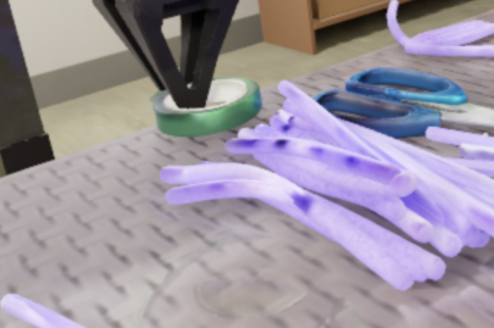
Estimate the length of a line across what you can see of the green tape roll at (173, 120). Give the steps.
True size ~ 5.8 cm
Edge pixels: (155, 119), (260, 95)
Apparent size = sqrt((260 - 155)**2 + (119 - 95)**2) = 108 px
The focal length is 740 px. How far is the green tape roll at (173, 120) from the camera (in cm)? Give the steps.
Depth = focal length * true size / apparent size = 740 * 5.8 / 108 = 39.7 cm
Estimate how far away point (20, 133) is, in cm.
74.7
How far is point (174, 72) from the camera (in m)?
0.41
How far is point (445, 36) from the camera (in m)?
0.51
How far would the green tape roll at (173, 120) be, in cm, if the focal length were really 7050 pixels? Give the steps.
Depth = focal length * true size / apparent size = 7050 * 5.8 / 108 = 378.6 cm
